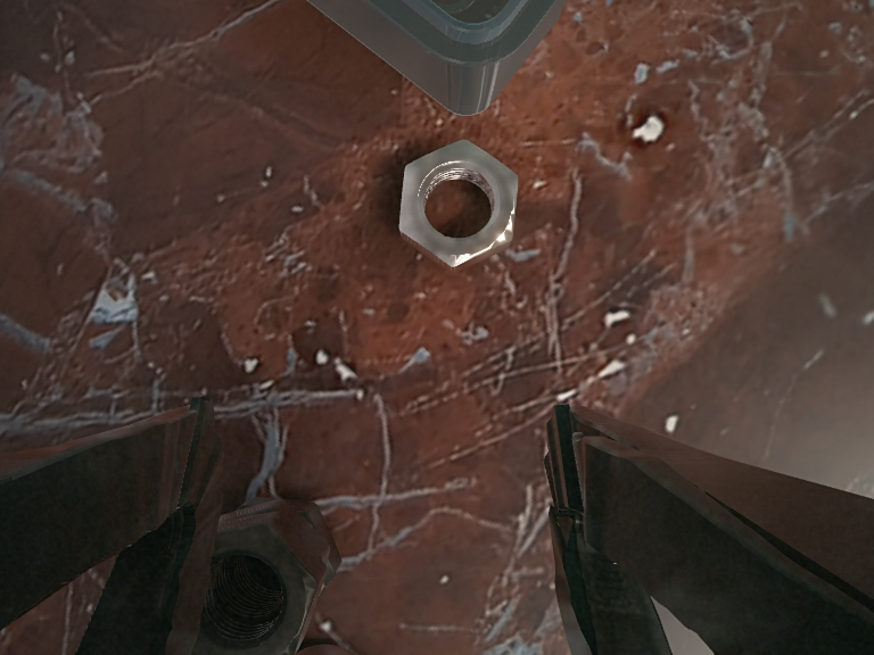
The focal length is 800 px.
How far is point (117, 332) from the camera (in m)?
0.18
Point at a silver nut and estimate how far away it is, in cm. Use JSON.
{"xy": [447, 164], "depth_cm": 16.4}
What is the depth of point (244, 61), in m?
0.18
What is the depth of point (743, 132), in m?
0.18
